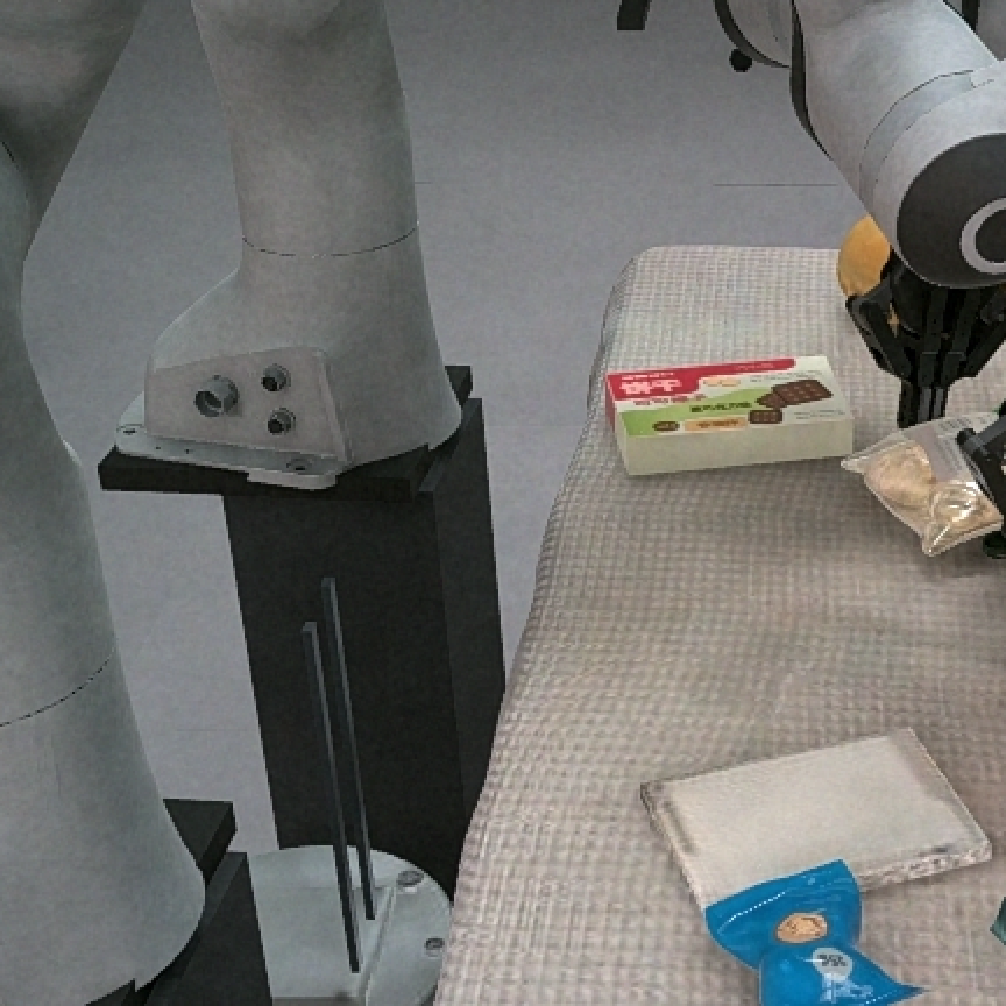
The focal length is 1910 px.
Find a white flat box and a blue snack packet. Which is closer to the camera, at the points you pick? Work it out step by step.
White flat box: at (790, 830), depth: about 90.2 cm
Blue snack packet: at (799, 939), depth: about 79.5 cm
Depths: 79.5 < 90.2
Closer: blue snack packet
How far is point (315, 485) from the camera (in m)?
1.20
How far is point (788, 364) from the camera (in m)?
1.32
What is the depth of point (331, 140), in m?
1.13
